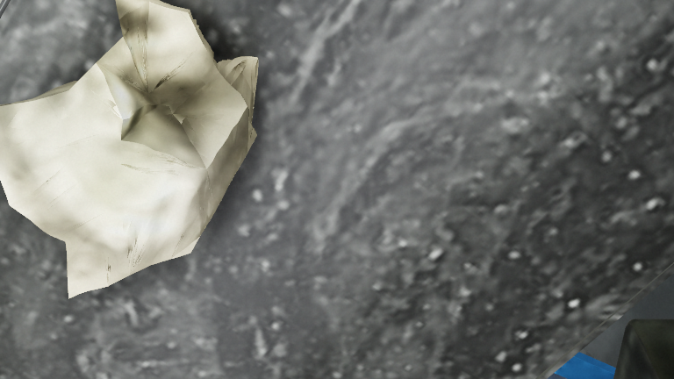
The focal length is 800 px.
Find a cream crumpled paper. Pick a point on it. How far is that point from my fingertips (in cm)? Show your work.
Where the fingertips would meet: pixel (252, 309), depth ≈ 10.4 cm
Cream crumpled paper: pixel (121, 150), depth ≈ 16.1 cm
Ahead = object depth − fingertip depth = 16.1 − 10.4 = 5.7 cm
Right of the fingertips ≈ -3.2 cm
Down from the fingertips ≈ -2.3 cm
Distance = √(ahead² + right² + down²) = √(5.7² + (-3.2)² + (-2.3)²) = 6.9 cm
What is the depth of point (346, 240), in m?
0.22
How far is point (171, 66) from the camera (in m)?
0.17
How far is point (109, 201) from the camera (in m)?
0.17
